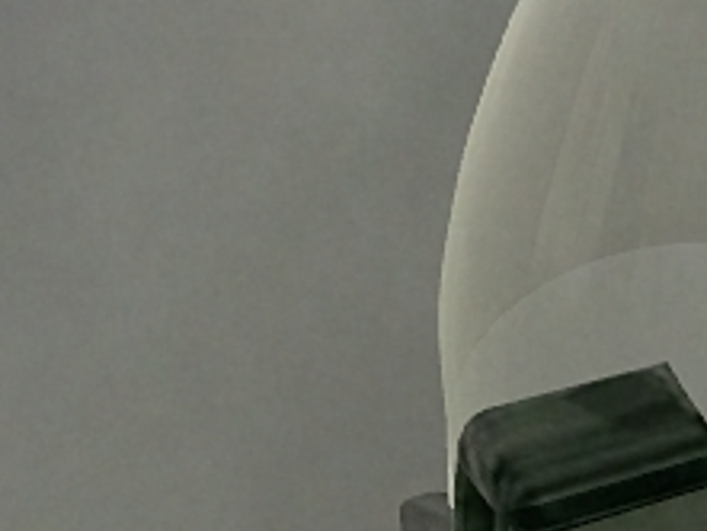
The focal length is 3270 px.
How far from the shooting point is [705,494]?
0.946 feet

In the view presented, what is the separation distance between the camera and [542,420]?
291 millimetres

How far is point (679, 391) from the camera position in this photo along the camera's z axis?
0.29m

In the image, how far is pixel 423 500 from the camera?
398mm
